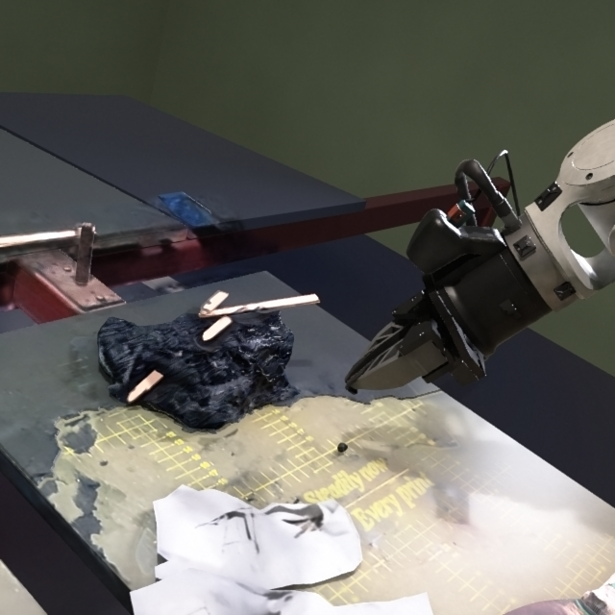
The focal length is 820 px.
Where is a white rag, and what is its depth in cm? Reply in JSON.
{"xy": [247, 556], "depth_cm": 52.5}
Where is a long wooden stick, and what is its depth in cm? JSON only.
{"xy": [283, 304], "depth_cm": 72.1}
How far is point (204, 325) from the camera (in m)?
0.691
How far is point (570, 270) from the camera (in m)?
0.567
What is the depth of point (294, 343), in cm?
80.2
